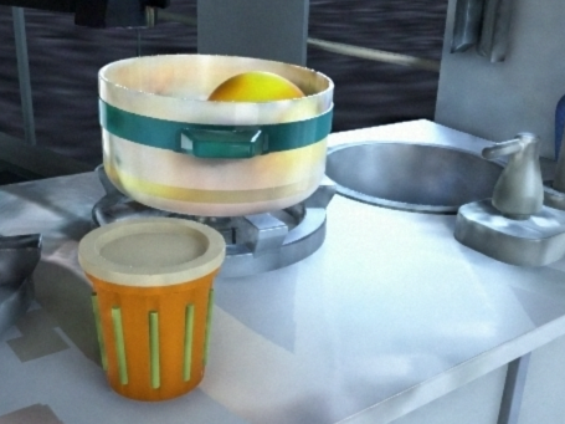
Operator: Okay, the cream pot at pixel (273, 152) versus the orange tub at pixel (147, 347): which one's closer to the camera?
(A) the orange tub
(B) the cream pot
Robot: A
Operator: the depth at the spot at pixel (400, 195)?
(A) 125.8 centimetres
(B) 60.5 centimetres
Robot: B
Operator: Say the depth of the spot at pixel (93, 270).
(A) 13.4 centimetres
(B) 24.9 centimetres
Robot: B
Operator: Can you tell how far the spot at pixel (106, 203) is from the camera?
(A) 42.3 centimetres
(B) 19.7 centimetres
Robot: A
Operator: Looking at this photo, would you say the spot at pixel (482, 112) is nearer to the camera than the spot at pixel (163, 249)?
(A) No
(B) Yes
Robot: A
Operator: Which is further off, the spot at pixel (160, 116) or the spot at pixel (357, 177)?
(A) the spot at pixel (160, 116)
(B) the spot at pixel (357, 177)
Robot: B
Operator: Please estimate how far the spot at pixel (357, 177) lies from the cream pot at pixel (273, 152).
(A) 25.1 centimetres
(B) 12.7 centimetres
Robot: A
